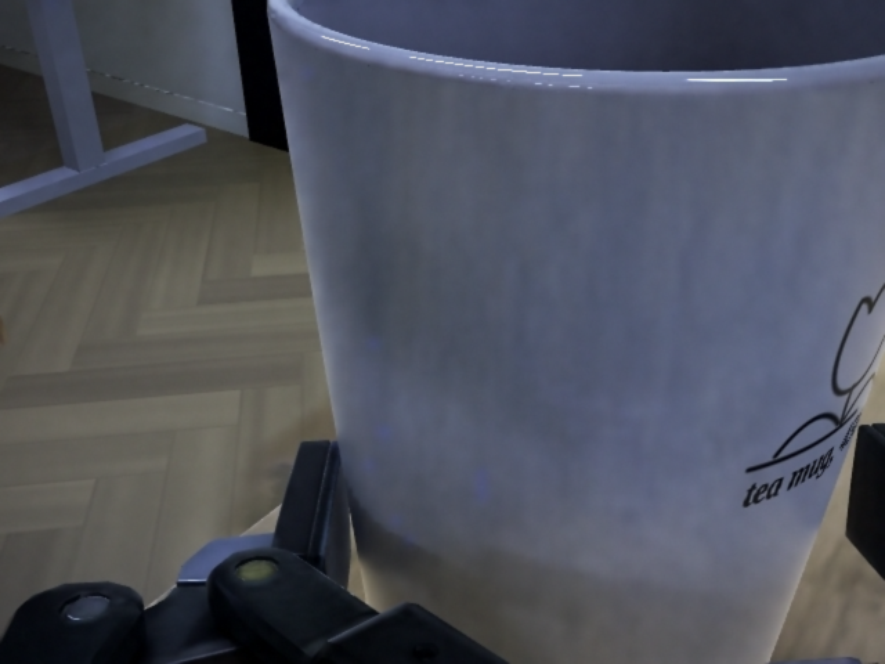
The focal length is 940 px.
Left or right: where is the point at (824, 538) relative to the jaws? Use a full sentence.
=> The side of the gripper that the point at (824, 538) is on is the right.
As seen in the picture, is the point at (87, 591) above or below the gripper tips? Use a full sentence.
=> The point at (87, 591) appears below the gripper tips in the picture.
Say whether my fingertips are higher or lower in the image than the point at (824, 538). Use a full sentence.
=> The fingertips are higher in the image.
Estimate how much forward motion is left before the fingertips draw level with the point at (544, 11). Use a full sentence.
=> The approach depth from the fingertips to the point at (544, 11) is about 0.7 cm.
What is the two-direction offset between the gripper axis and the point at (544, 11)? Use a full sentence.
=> The alignment correction needed for the point at (544, 11) in the end effector's frame is 0.9 cm to the left and 7.6 cm up.
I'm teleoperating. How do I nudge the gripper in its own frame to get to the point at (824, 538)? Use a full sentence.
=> The fingertips will meet the point at (824, 538) after a gripper-frame move of 6.1 cm to the right, 3.6 cm down and 3.0 cm forward.
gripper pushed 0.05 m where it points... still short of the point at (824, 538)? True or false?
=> false
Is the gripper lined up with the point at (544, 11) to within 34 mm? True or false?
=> false
